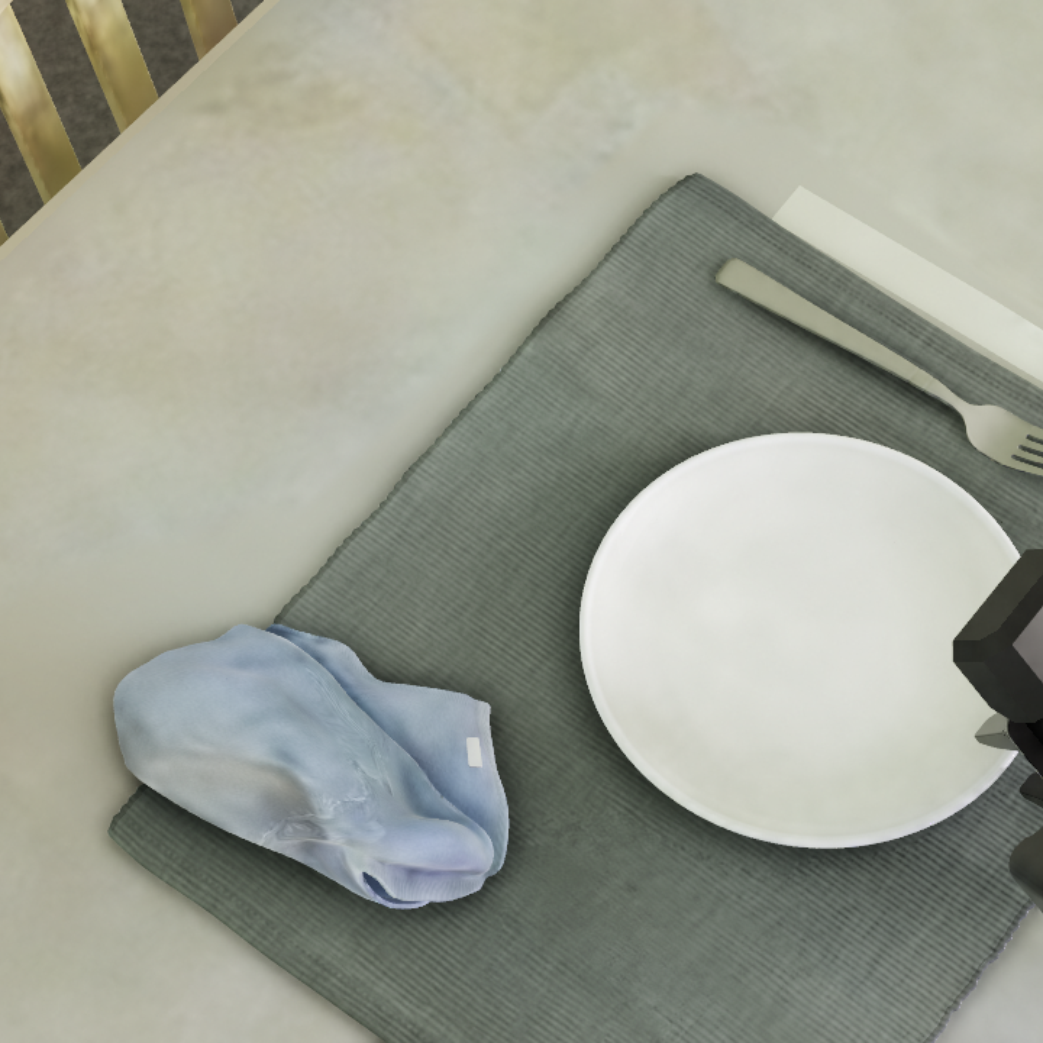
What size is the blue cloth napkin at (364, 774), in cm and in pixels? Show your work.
Actual size ≈ 17.8 cm
Edges: (126, 676), (508, 834)
Size in the image = √((508 - 126)² + (834 - 676)²) = 413 px
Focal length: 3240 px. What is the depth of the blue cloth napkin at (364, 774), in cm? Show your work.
Depth = focal length × actual size / size in the image = 3240 × 17.8 / 413 = 139.6 cm
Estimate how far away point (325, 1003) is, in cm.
135.0
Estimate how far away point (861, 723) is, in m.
1.382
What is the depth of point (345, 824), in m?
1.316
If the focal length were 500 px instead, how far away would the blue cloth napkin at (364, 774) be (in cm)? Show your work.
Depth = focal length × actual size / size in the image = 500 × 17.8 / 413 = 21.5 cm
